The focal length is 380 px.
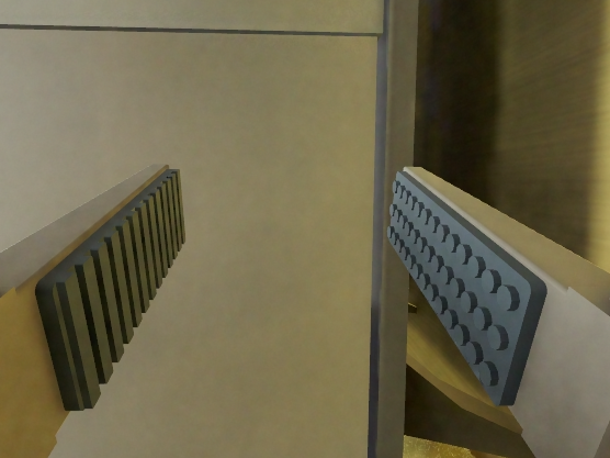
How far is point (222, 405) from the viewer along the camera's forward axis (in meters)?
0.213

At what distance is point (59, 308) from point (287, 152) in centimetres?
16.5

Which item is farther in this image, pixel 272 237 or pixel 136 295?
pixel 272 237

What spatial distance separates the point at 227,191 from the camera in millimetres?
199

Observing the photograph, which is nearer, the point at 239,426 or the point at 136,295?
the point at 136,295

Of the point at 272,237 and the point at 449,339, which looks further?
the point at 449,339

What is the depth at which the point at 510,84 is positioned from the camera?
301mm

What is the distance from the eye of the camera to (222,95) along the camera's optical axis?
7.61 inches

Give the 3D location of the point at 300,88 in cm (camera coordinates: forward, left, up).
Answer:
(19.6, 0.3, 7.3)

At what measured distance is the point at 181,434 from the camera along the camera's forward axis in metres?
0.213

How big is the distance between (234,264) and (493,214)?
15.7cm

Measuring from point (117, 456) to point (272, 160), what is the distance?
18.4 centimetres

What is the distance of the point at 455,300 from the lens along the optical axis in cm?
6.4

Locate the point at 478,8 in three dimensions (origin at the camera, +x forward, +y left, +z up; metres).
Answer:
(0.346, -0.158, 0.201)

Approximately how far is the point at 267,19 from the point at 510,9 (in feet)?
0.722

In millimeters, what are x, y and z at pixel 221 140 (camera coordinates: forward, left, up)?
(196, 44, 47)

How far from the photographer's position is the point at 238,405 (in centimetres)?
21.4

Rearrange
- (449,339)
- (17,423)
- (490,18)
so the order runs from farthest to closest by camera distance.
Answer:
1. (449,339)
2. (490,18)
3. (17,423)

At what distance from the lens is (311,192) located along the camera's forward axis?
0.203m

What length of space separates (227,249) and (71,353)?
158mm

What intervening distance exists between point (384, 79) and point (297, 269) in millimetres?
112

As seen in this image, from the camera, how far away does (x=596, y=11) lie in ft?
0.724

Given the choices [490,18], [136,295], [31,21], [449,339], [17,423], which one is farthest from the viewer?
[449,339]
